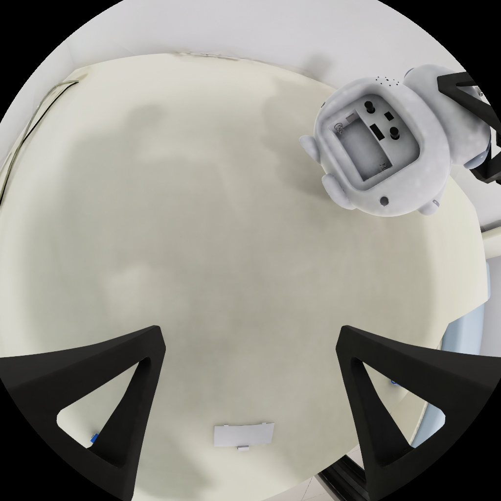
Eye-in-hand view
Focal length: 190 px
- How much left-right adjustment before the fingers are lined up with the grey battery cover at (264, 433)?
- right 13mm
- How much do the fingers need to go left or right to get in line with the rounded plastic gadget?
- right 108mm
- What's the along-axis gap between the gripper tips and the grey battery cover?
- 18mm
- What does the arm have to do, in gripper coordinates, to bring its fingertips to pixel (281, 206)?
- right 30mm, up 52mm and forward 124mm
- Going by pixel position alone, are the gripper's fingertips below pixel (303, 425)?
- no
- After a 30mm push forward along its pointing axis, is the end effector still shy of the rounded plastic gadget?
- yes
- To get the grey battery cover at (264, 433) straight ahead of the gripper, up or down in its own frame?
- down
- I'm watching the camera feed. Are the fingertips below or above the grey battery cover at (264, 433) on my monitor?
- above
